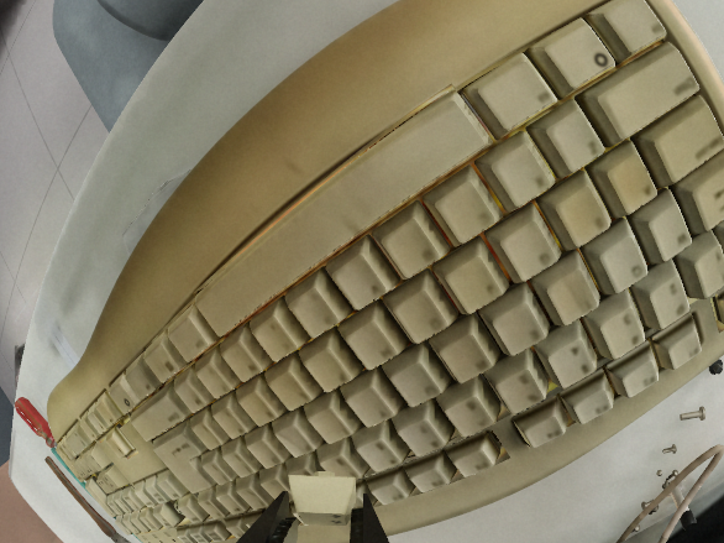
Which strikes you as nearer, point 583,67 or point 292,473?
point 583,67

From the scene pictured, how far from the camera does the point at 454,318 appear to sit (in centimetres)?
11.5

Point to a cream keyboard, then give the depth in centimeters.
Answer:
(468,350), 11.3 centimeters

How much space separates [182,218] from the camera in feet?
0.450

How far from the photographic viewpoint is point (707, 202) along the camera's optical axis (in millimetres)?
82

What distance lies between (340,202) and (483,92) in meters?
0.052

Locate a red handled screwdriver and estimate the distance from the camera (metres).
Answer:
(21,403), 0.247 metres

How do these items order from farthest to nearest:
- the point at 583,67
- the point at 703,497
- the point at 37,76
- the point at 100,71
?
1. the point at 37,76
2. the point at 100,71
3. the point at 703,497
4. the point at 583,67

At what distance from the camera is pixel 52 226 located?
89.8cm

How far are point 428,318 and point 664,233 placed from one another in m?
0.078

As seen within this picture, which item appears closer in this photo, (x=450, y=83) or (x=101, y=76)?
(x=450, y=83)

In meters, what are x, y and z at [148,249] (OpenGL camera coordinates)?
(-0.090, 0.011, -0.146)

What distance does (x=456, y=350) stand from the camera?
11.4 cm

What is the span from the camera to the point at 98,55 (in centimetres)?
41.4

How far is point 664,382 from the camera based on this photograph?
10.4 centimetres

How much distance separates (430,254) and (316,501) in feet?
0.241

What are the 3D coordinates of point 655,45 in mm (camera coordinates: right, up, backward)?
(93, 75, -83)

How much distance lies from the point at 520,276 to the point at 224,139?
11.0cm

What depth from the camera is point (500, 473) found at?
12.8 cm
